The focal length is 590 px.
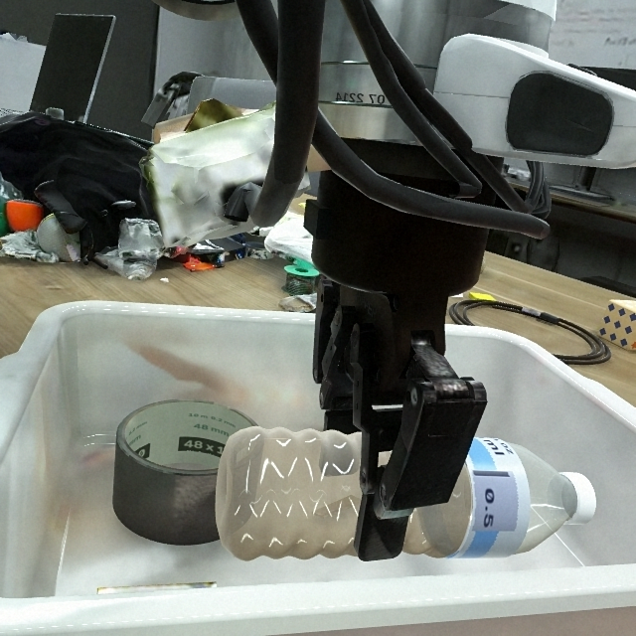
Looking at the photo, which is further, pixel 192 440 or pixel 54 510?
pixel 192 440

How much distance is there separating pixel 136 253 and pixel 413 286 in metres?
0.604

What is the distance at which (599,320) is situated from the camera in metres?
0.935

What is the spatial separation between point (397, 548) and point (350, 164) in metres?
0.208

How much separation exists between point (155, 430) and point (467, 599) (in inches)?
9.34

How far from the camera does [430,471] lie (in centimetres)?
21.8

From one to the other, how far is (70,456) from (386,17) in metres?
0.318

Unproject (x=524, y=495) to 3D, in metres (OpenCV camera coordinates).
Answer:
(0.101, 0.087, 0.288)

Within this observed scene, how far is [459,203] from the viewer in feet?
0.448

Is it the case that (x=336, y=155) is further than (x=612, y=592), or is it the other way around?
(x=612, y=592)

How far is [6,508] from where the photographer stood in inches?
9.29

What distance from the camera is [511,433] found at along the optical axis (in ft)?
1.480

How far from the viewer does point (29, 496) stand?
0.901 ft

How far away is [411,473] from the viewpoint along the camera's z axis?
0.707 ft

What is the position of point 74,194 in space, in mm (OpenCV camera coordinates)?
(-312, -158, 753)

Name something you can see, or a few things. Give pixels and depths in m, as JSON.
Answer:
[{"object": "crumpled silver wrapper", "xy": [135, 256], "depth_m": 0.761}, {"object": "laptop", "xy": [83, 64], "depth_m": 1.135}, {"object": "coiled dark cable", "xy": [521, 309], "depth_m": 0.898}, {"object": "clear plastic water bottle", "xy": [255, 504], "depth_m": 0.250}, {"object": "green spool", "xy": [296, 274], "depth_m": 0.778}]

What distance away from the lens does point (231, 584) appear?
30.5cm

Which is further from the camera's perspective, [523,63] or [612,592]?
[612,592]
